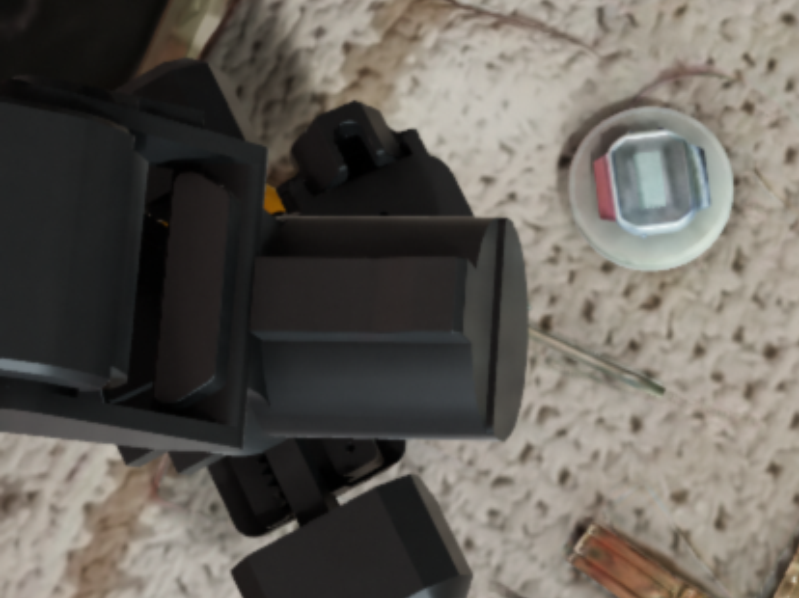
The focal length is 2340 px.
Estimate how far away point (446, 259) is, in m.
0.56
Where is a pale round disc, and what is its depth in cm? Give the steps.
Position in the image: (686, 242)
Opposite edges: (567, 188), (732, 188)
Size in the image = 732 - 567 = 165 px
Real size ≈ 5.6 cm
Depth = focal length × real size / size in the image = 2340 × 5.6 / 165 = 79.4 cm
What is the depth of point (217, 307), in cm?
55.7
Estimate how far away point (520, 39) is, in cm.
80.6
